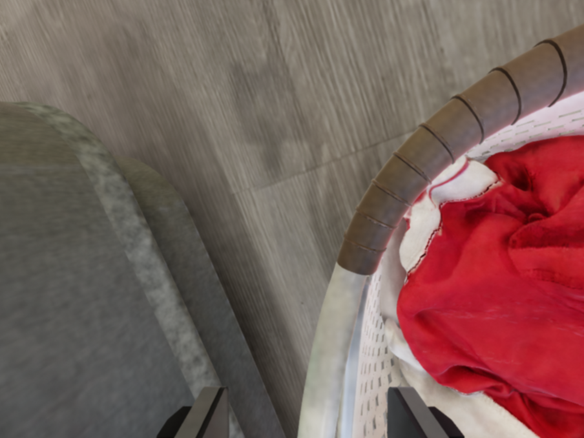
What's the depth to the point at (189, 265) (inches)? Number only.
7.4

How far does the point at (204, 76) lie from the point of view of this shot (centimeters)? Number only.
23.5

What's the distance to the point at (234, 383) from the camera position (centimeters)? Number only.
18.7

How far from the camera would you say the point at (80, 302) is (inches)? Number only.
4.2

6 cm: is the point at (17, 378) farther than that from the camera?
yes

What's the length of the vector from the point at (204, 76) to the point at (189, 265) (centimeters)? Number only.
16.6

